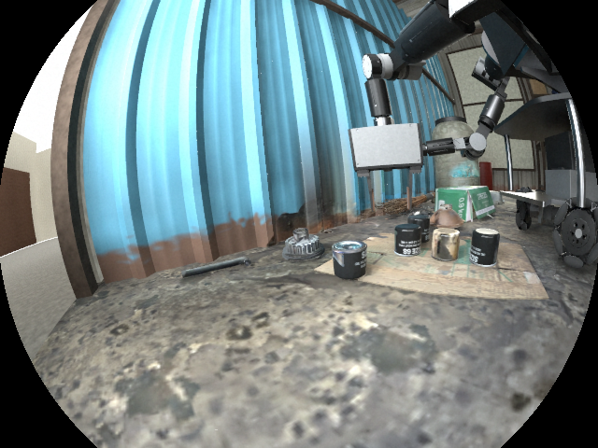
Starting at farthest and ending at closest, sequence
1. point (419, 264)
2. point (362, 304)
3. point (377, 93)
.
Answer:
1. point (419, 264)
2. point (377, 93)
3. point (362, 304)

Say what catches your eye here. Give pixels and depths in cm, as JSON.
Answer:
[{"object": "black oil filter", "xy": [350, 268], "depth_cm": 35.6}, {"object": "worn oil filter", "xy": [447, 244], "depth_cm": 35.1}, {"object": "rusty headlight bowl", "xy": [440, 218], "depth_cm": 59.4}, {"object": "grey gear pulley", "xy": [306, 252], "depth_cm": 50.1}]

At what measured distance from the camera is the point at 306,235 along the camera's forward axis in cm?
51.8

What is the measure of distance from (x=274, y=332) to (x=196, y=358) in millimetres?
107

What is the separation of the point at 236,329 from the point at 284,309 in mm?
80

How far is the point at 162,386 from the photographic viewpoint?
5.44 inches

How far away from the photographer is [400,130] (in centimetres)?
32.7

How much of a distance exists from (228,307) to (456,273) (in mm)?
413

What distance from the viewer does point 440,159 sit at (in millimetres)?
1210

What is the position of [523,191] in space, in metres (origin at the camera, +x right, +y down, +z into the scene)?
(0.647, -0.093, 0.338)

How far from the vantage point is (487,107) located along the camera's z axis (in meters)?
0.494

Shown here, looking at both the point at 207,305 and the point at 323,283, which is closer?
the point at 207,305

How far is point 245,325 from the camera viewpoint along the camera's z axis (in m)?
0.264

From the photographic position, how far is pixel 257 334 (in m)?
0.242

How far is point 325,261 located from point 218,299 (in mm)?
256

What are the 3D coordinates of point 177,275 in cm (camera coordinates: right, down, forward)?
(-31.2, 13.4, 46.1)

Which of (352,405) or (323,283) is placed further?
(323,283)

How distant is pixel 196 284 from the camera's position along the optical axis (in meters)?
0.410
